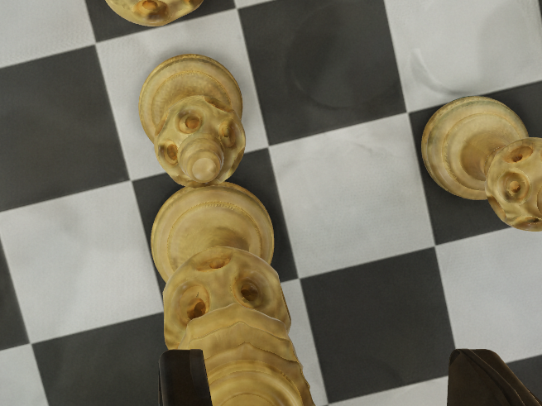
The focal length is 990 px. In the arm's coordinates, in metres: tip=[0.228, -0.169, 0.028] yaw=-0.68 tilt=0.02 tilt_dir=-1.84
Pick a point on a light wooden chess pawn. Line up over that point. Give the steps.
Light wooden chess pawn: pixel (482, 142)
Where the gripper would land: (266, 271)
Error right in the picture ≈ 0.061 m
Error up in the picture ≈ 0.021 m
Picture right, in the arm's axes = (cos(yaw), sin(yaw)) = (cos(-0.68), sin(-0.68)) = (0.778, -0.629)
Picture up, in the arm's axes = (-sin(yaw), cos(yaw)) = (0.629, 0.778)
Move = error right · picture right + error up · picture up = 0.061 · (0.778, -0.629) + 0.021 · (0.629, 0.778) = (0.061, -0.022) m
New position = tip + move = (0.228, -0.169) + (0.061, -0.022) = (0.289, -0.191) m
Distance to move = √(0.061² + (-0.022)²) = 0.065 m
Already lined up (within 0.02 m)? 0.065 ≥ 0.02, so no
